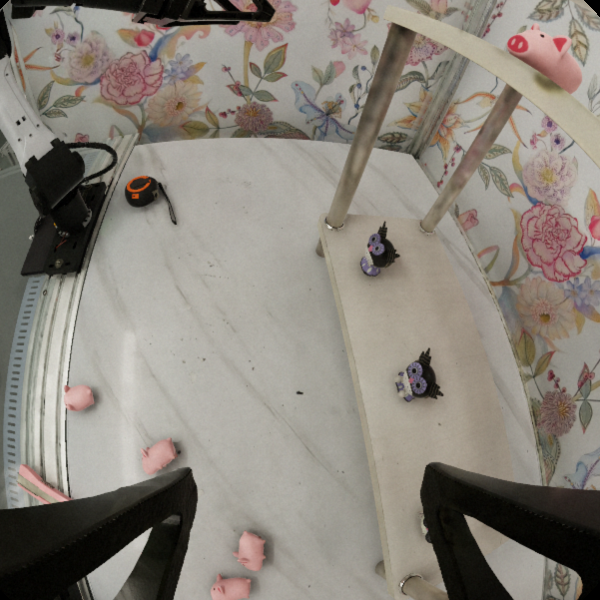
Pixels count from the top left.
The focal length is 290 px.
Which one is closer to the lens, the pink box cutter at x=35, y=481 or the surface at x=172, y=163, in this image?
the pink box cutter at x=35, y=481

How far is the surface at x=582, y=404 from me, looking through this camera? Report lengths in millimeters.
293mm

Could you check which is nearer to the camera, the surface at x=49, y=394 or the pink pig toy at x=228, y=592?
the pink pig toy at x=228, y=592

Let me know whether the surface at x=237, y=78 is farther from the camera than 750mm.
no

